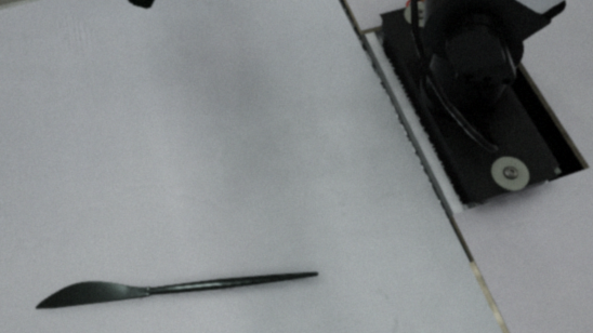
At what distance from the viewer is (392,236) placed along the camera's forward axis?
15.68 inches

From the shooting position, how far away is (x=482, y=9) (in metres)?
0.309

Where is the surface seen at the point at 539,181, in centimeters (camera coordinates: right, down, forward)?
(19.0, 1.1, 39.1)

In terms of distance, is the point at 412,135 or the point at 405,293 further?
the point at 412,135

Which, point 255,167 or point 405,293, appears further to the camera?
point 255,167

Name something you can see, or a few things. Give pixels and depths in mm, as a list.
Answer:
- dark thin utensil (74,291): 378 mm

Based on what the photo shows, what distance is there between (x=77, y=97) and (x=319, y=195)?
240 millimetres

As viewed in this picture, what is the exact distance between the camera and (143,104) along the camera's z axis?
45.6 cm

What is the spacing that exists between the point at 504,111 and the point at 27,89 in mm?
425

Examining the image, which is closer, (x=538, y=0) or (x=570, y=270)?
(x=538, y=0)

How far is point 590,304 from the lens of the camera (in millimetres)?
370

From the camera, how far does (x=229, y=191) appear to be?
0.416 meters

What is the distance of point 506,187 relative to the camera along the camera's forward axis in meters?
0.388

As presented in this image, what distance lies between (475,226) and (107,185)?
0.302 meters

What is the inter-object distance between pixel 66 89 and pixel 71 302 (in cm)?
20.0

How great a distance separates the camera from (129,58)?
48.0 centimetres

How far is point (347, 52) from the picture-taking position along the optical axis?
1.582 ft

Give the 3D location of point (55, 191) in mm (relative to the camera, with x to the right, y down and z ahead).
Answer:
(-200, 21, 417)
